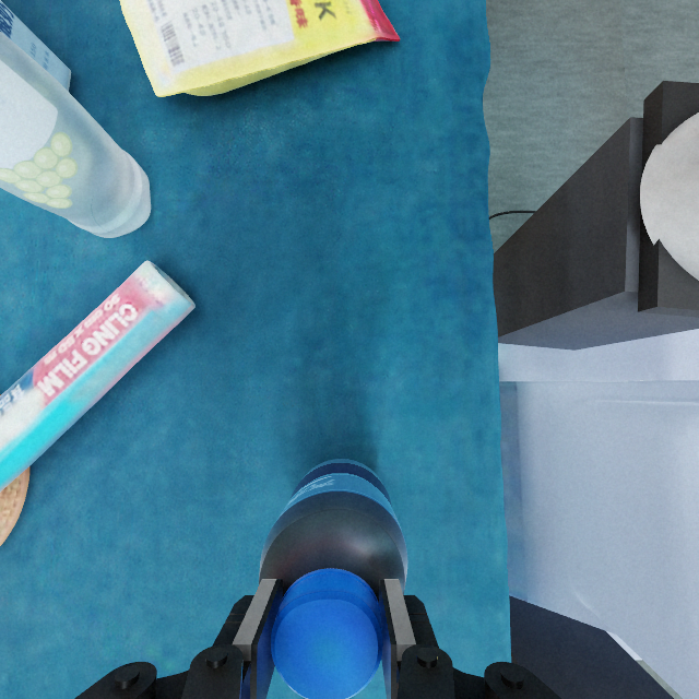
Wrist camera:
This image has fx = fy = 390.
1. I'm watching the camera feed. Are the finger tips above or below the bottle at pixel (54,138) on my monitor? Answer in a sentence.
The finger tips appear below the bottle at pixel (54,138) in the photo.
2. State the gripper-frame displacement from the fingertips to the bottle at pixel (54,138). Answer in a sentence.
Shift 5.7 inches left, 8.0 inches up and 2.2 inches forward.
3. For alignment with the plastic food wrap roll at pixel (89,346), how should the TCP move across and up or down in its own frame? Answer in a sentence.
The move is 6.4 inches left and 4.0 inches up.
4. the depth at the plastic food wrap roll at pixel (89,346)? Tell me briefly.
Roughly 10.1 inches.
